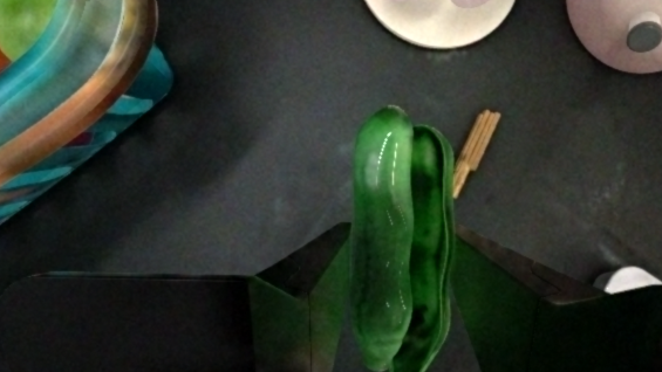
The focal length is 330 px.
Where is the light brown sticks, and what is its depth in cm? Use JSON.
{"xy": [478, 133], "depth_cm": 24.6}
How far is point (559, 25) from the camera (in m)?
0.266
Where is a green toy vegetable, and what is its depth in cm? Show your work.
Location: (389, 209)
Opposite edges: (379, 371), (383, 107)
Size in pixels = sqrt((383 - 379)^2 + (371 - 107)^2) = 264 px
Actual size ≈ 8.1 cm
Depth = focal length * actual size / size in pixels = 330 * 8.1 / 264 = 10.1 cm
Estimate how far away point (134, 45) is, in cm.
11.5
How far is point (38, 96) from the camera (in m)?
0.108
